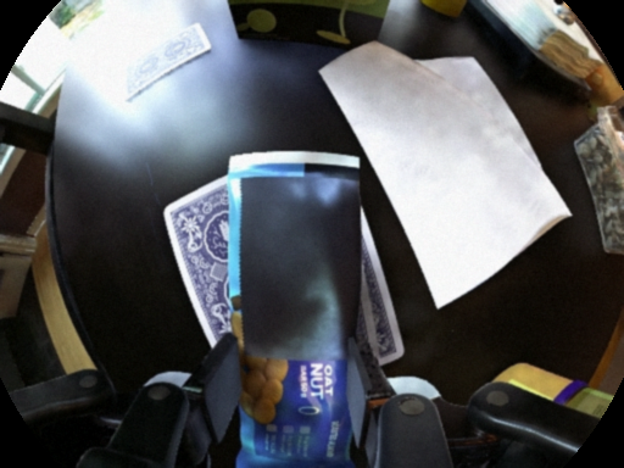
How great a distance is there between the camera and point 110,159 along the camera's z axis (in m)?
0.13

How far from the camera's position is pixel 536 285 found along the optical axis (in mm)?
120

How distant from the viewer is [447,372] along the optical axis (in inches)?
4.43

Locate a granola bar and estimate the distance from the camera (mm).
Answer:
[293,305], 73 mm

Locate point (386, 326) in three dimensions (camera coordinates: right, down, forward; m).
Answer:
(0.039, 0.048, 0.112)

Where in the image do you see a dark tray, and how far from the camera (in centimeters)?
(521,68), 13.7 centimeters

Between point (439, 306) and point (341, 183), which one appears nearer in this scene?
point (341, 183)

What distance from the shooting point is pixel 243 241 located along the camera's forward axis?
3.04 inches

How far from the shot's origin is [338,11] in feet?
0.35

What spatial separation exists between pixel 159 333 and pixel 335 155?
13.8 cm

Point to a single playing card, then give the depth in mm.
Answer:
(173, 49), 141 mm

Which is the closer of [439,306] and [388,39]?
[439,306]

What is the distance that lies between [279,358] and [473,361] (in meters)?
0.13

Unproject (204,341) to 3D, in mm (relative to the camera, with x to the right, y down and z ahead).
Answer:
(-61, 61, 114)

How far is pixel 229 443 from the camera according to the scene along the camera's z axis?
10.4 centimetres

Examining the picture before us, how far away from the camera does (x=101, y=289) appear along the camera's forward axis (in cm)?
11.6

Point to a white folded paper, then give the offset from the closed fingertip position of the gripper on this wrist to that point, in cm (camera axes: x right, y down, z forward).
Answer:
(467,229), offset (10.0, -4.9, 4.1)

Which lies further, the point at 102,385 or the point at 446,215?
the point at 446,215

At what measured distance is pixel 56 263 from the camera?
0.14 meters

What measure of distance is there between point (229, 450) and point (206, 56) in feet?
0.95

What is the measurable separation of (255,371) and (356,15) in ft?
0.66
